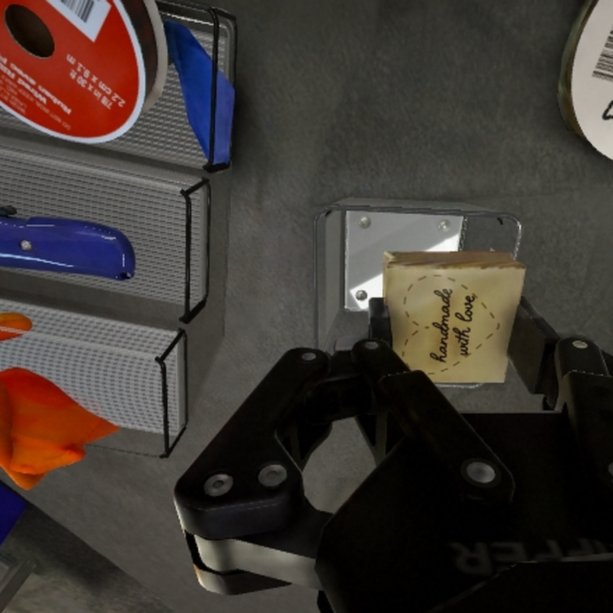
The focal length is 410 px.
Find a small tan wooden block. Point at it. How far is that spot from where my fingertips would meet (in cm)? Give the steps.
Where the fingertips would meet: pixel (444, 316), depth ≈ 17.1 cm
Small tan wooden block: pixel (460, 337), depth ≈ 16.1 cm
Forward = object depth - fingertip depth = 16.1 - 17.1 = -1.0 cm
Right of the fingertips ≈ 0.4 cm
Down from the fingertips ≈ 0.8 cm
Distance = √(forward² + right² + down²) = √((-1.0)² + 0.4² + 0.8²) = 1.3 cm
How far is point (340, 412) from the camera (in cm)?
12.3
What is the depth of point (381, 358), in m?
0.116
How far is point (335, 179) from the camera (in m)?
0.259
